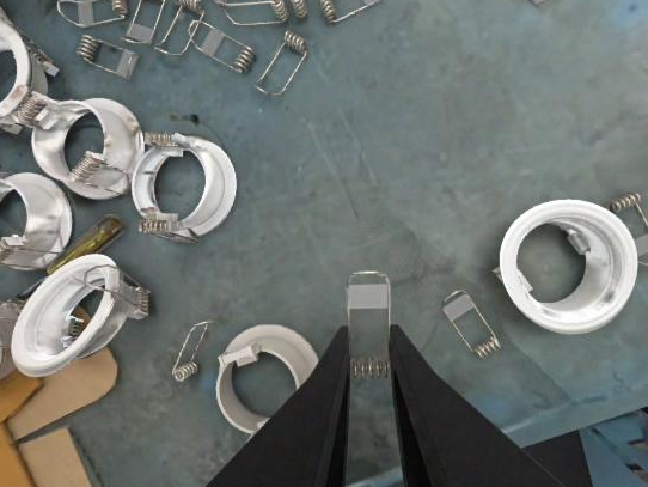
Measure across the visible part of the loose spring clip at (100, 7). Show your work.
Real size: about 4.0 cm
Edges: (63, 16), (126, 1)
Size in pixels = sqrt((126 - 63)^2 + (16 - 1)^2) = 65 px
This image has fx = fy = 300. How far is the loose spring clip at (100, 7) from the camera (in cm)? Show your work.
Depth = focal length * real size / size in pixels = 300 * 4.0 / 65 = 18.5 cm
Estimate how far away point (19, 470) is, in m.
0.184
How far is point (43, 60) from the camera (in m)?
0.183
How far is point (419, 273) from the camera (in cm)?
17.1
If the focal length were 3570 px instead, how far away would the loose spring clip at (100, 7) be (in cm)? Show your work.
Depth = focal length * real size / size in pixels = 3570 * 4.0 / 65 = 219.7 cm
